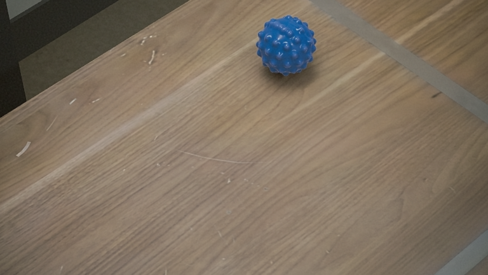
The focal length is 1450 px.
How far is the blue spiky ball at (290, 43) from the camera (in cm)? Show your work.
Actual size ≈ 6.2 cm
Opposite edges: (256, 51), (315, 39)
Size in pixels = √((315 - 256)² + (51 - 39)²) = 60 px
Depth = focal length · actual size / size in pixels = 1450 · 6.2 / 60 = 149.8 cm
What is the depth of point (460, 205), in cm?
138.0
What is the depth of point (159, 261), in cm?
134.8
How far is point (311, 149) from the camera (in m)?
1.44
